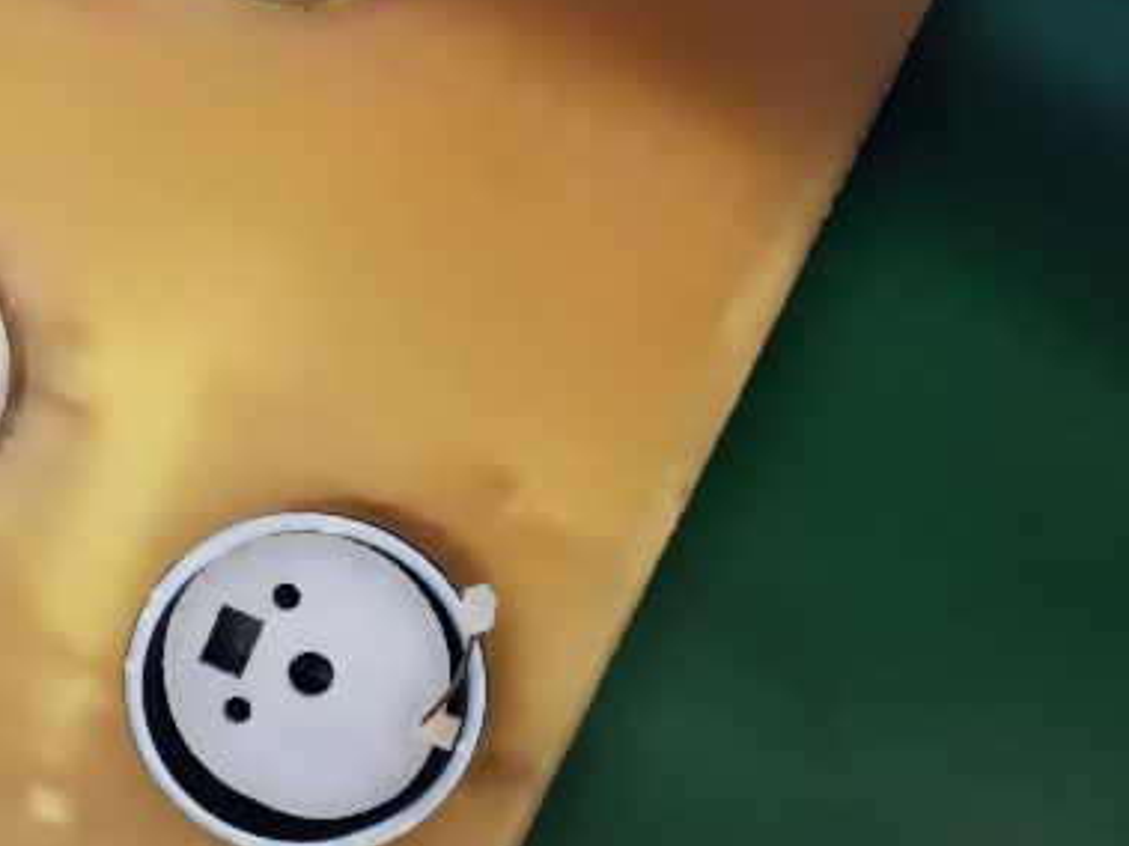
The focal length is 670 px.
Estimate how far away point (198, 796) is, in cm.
12.6
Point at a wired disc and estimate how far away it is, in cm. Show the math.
Location: (394, 656)
Edge pixels: (167, 625), (461, 723)
Size in the image = sqrt((461 - 167)^2 + (723 - 625)^2) = 310 px
True size: about 5.8 cm
Distance from the camera = focal length * true size / size in the image = 670 * 5.8 / 310 = 12.5 cm
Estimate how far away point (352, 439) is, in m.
0.132
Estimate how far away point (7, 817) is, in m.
0.137
